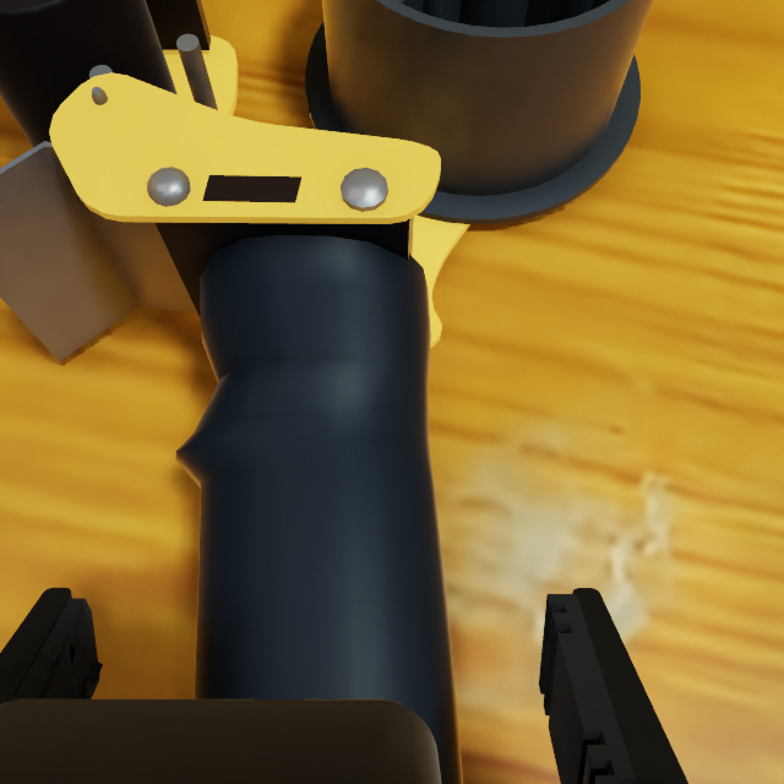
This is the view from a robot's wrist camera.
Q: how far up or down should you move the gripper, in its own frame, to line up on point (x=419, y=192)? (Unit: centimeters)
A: Shift 5.4 cm up.
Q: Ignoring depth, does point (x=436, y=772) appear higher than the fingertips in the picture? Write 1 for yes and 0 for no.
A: 0.
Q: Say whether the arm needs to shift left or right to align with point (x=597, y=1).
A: Pretty sure it's right.
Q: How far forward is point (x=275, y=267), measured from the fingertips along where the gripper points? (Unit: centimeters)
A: 3.9 cm from the fingertips.
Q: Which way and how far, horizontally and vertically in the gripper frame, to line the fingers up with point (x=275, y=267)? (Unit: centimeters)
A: It's 0.9 cm left and 4.3 cm up.
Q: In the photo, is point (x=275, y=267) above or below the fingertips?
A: In the photo, point (x=275, y=267) is above the fingertips.
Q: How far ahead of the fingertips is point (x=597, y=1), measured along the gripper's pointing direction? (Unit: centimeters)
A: Roughly 11.0 cm.
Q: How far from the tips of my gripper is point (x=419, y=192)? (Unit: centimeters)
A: 6.9 cm away.
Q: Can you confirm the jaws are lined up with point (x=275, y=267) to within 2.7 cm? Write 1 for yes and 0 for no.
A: 0
